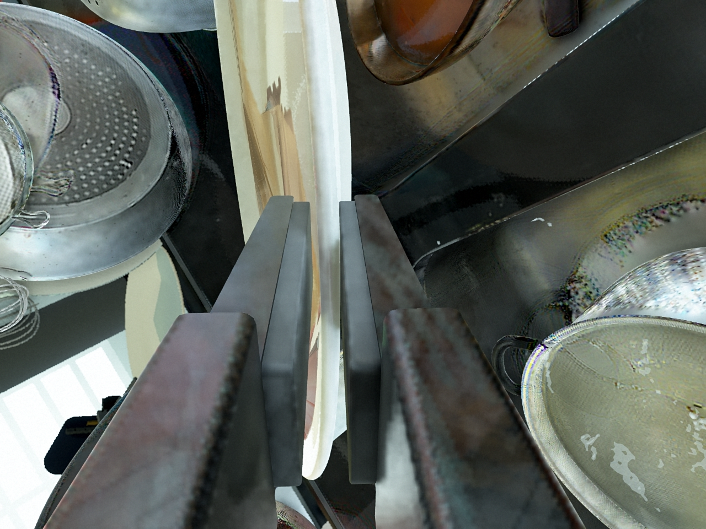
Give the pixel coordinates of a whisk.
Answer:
(26, 300)

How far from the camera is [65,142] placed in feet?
1.172

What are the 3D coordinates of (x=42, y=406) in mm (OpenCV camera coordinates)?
(-251, 115, 368)

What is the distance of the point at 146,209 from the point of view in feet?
1.258

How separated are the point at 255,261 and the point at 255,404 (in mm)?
26

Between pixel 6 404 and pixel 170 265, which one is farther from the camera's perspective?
pixel 170 265

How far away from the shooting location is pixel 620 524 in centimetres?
36.0

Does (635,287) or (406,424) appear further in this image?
(635,287)

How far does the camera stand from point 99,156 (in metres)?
0.367

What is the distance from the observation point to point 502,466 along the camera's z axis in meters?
0.026

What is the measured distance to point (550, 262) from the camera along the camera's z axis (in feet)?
1.476

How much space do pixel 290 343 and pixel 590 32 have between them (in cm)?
38.3

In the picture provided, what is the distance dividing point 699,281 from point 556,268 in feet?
0.529

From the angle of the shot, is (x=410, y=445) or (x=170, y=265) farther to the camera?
(x=170, y=265)

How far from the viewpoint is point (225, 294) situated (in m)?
0.054

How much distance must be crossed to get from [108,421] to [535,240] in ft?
1.304

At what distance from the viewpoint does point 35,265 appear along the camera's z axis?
1.144 ft

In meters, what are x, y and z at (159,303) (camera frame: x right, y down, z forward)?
(-0.181, 0.037, 0.427)
